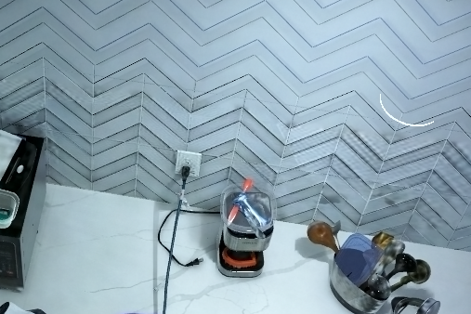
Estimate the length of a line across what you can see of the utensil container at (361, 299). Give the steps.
Physical size ≈ 18.5 cm
Edges: (330, 273), (378, 310)
Apparent size = √((378 - 330)² + (310 - 273)²) = 61 px
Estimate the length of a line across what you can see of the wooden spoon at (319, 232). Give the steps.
Physical size ≈ 9.7 cm
Edges: (307, 227), (335, 240)
Apparent size = √((335 - 307)² + (240 - 227)²) = 31 px
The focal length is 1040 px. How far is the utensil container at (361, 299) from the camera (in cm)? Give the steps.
Depth = focal length · physical size / apparent size = 1040 · 18.5 / 61 = 315.4 cm
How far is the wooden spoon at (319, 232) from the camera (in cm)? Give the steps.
Depth = focal length · physical size / apparent size = 1040 · 9.7 / 31 = 325.4 cm
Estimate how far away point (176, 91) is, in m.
3.057
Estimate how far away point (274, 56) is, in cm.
286.7
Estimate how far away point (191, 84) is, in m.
3.019
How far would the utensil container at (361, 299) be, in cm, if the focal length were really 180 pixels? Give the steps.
Depth = focal length · physical size / apparent size = 180 · 18.5 / 61 = 54.6 cm
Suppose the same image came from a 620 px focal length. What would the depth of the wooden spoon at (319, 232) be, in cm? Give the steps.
Depth = focal length · physical size / apparent size = 620 · 9.7 / 31 = 194.0 cm
